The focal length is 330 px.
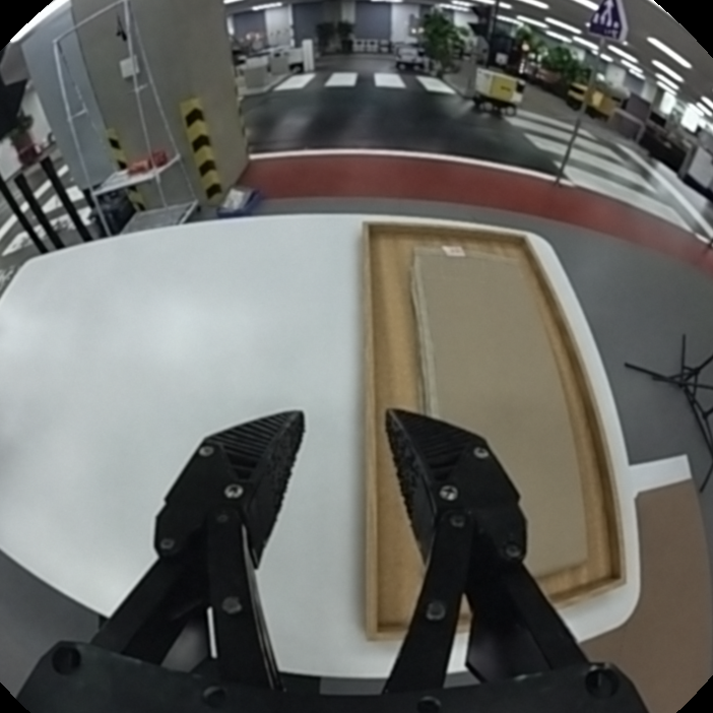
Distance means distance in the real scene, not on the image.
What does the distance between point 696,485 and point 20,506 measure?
2.26m

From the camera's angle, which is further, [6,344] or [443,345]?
[6,344]

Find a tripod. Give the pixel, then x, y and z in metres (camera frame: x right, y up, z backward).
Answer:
(711, 410), at (1.810, -0.253, -0.931)

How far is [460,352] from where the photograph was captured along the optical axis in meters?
0.33

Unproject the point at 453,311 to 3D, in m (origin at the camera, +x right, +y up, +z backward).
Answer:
(0.111, 0.052, -0.362)

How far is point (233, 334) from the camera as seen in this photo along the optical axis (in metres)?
0.37

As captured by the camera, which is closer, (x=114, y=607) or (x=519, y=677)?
(x=519, y=677)

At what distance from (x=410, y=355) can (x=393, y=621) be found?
0.26 metres

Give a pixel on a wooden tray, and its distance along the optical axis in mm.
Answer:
(606, 480), 251 mm

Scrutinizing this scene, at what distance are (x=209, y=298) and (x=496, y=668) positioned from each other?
17.55 inches

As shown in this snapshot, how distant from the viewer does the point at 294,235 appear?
466mm

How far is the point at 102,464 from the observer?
27.4cm

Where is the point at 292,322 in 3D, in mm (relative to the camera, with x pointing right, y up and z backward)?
(-75, 40, -375)

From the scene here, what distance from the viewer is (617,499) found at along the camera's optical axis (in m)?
0.23

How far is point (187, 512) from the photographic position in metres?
0.07

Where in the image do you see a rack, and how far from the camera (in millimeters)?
(167, 209), 1554 millimeters

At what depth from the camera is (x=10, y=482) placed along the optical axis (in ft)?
0.79

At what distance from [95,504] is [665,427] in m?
2.00

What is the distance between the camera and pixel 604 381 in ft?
1.10

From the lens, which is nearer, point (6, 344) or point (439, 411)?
point (439, 411)
